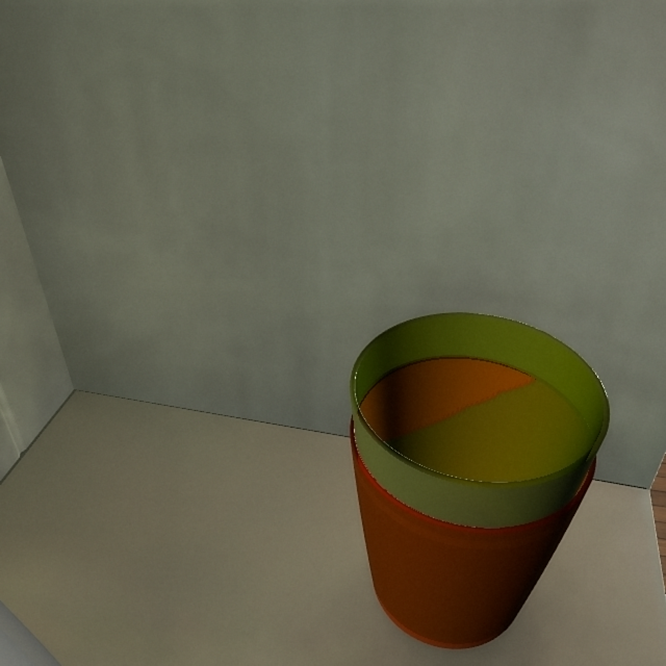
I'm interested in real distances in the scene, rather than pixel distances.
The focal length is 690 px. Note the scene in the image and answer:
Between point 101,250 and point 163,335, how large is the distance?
0.159 feet

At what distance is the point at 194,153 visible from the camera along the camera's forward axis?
0.855 ft

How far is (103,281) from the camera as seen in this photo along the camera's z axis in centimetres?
31.1

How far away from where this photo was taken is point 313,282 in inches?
11.16

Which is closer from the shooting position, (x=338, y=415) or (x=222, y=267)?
(x=222, y=267)

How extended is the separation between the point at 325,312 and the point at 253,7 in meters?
0.120

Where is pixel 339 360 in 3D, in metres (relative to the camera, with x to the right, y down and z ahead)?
(0.003, 0.012, 0.306)

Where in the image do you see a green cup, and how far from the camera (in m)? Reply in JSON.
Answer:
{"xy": [418, 404], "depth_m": 0.254}

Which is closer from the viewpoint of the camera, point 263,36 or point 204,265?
point 263,36

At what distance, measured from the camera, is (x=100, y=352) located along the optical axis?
1.113ft

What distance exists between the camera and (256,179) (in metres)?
0.261

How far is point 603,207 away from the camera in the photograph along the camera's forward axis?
0.773 ft

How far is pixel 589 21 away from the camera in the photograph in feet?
0.666

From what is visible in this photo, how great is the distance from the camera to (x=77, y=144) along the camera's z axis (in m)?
0.270

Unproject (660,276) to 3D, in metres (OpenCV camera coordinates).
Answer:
(0.116, -0.020, 0.246)

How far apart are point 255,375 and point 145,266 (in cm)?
7.0

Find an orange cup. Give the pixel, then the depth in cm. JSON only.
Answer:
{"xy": [464, 571], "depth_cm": 20.4}

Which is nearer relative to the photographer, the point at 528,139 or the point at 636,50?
the point at 636,50

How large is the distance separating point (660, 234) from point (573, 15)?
80mm
